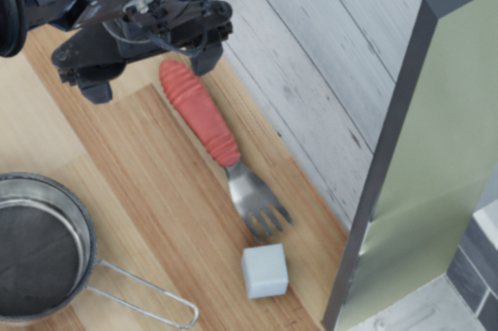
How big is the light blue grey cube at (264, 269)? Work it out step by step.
True size ≈ 3.2 cm
Opposite edges: (261, 245), (268, 295)
Size in the image = √((268 - 261)² + (295 - 245)²) = 50 px
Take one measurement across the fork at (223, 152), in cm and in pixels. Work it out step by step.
True size ≈ 11.5 cm
Opposite edges: (162, 60), (261, 209)
Size in the image = √((261 - 162)² + (209 - 60)²) = 179 px
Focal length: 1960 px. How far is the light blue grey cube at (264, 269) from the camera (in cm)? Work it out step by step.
Distance = focal length · true size / size in the image = 1960 · 3.2 / 50 = 125.4 cm
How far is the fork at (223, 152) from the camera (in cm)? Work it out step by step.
Distance = focal length · true size / size in the image = 1960 · 11.5 / 179 = 125.9 cm
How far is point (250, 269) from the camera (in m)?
1.17
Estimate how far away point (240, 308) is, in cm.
118.4
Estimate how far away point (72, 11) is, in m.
0.94
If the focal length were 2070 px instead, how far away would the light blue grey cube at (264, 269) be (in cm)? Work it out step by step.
Distance = focal length · true size / size in the image = 2070 · 3.2 / 50 = 132.5 cm
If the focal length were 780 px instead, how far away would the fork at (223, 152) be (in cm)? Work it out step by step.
Distance = focal length · true size / size in the image = 780 · 11.5 / 179 = 50.1 cm
